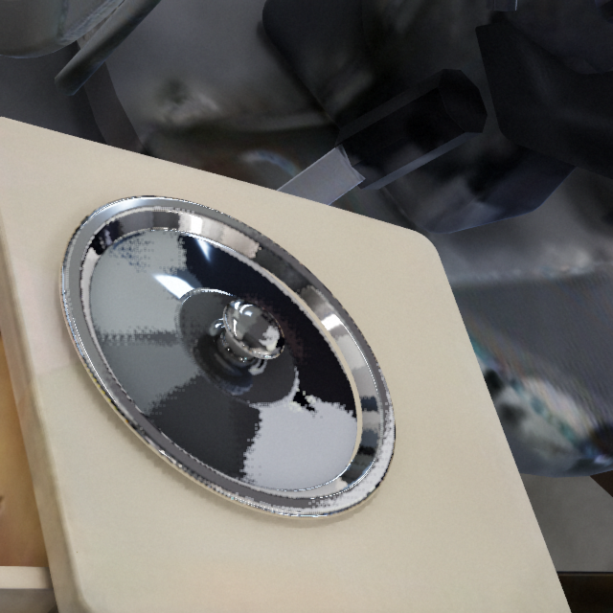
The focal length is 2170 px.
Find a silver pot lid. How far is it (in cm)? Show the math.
Position in the image: (238, 431)
Edges: (86, 216), (369, 499)
Size in pixels = sqrt((369 - 86)**2 + (499 - 216)**2) = 400 px
Real size ~ 9.8 cm
Depth = focal length * real size / size in pixels = 2170 * 9.8 / 400 = 53.2 cm
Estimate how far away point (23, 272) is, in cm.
51.4
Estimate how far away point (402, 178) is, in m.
1.395
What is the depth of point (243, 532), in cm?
50.1
